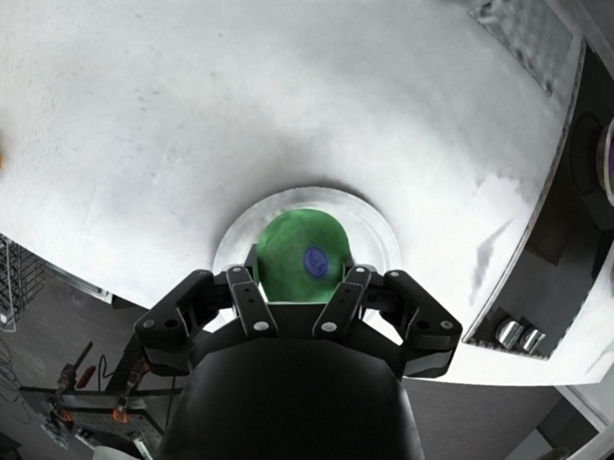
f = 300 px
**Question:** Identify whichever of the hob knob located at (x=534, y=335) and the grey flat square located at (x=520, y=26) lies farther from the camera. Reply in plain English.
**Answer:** Between the hob knob located at (x=534, y=335) and the grey flat square located at (x=520, y=26), the more distant from the lens is the hob knob.

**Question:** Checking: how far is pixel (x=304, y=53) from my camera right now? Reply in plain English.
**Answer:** In this image, the depth of pixel (x=304, y=53) is roughly 21.8 cm.

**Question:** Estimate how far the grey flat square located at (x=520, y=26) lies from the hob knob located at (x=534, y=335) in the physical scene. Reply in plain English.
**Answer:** The actual distance between the hob knob located at (x=534, y=335) and the grey flat square located at (x=520, y=26) is close to 43.4 cm.

